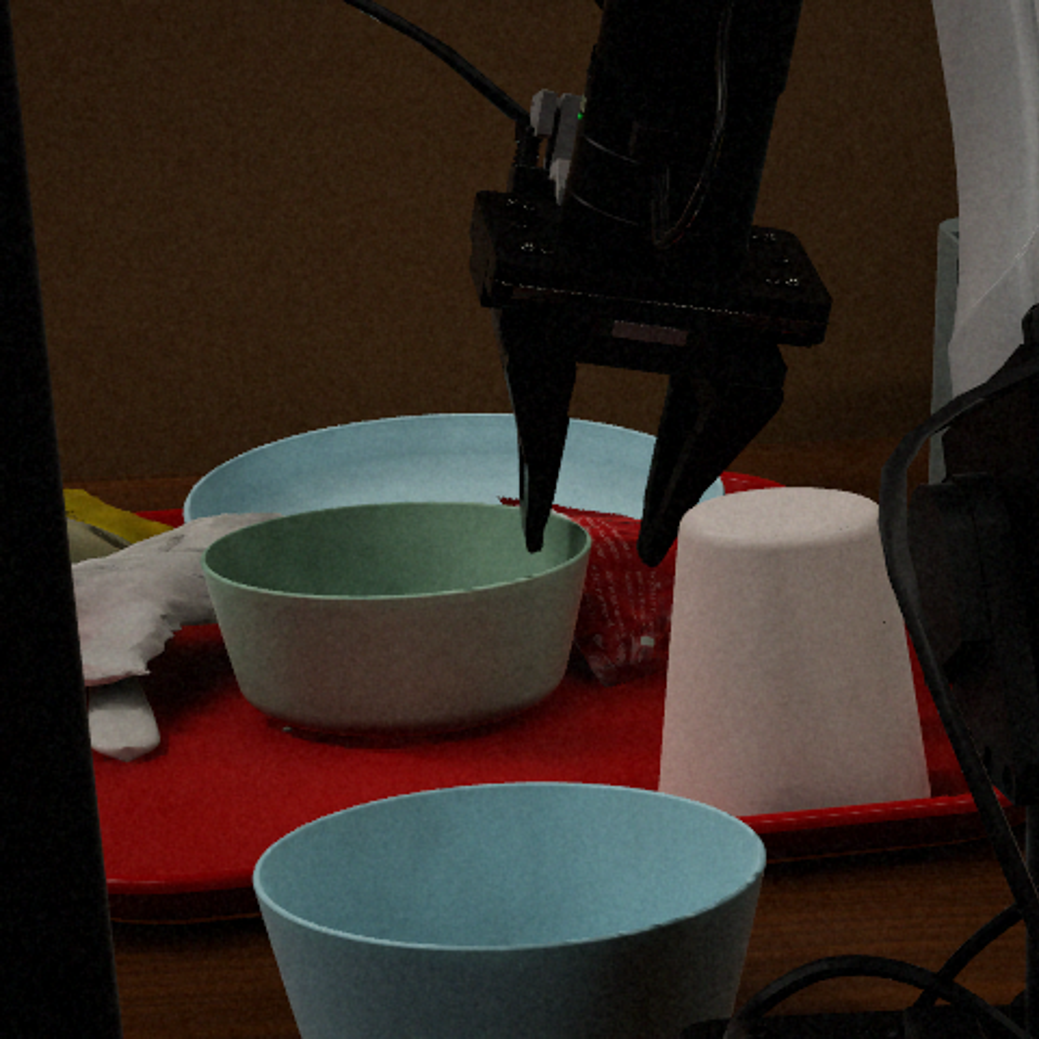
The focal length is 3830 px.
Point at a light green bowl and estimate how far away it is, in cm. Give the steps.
Position in the image: (373, 598)
Edge pixels: (219, 620), (575, 620)
Size in the image = 575 - 219 = 356 px
Real size ≈ 10.6 cm
Distance from the camera = focal length · real size / size in the image = 3830 · 10.6 / 356 = 114.0 cm
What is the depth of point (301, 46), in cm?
148.5
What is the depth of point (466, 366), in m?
1.52
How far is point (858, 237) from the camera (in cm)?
152.2
